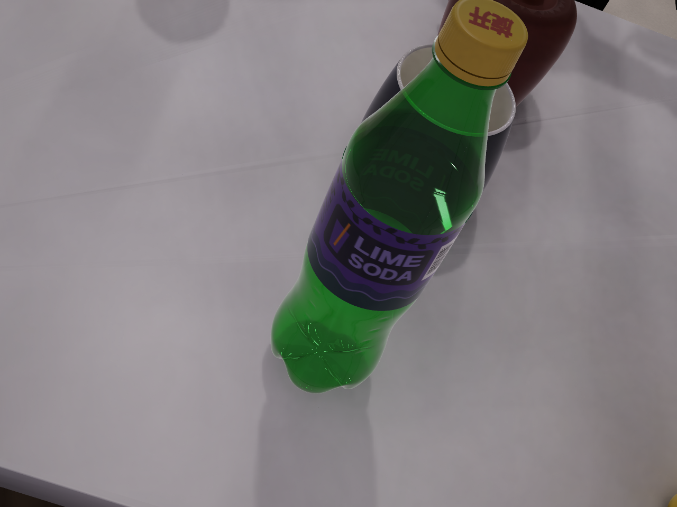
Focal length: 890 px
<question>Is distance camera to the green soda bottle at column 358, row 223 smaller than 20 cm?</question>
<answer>no</answer>
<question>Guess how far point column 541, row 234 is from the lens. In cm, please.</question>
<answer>61.6 cm</answer>
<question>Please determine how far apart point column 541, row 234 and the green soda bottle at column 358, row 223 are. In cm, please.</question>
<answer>27.5 cm</answer>
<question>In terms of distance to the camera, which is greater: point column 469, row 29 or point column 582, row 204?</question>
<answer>point column 582, row 204</answer>
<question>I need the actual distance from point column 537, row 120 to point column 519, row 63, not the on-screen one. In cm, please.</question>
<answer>7.3 cm</answer>
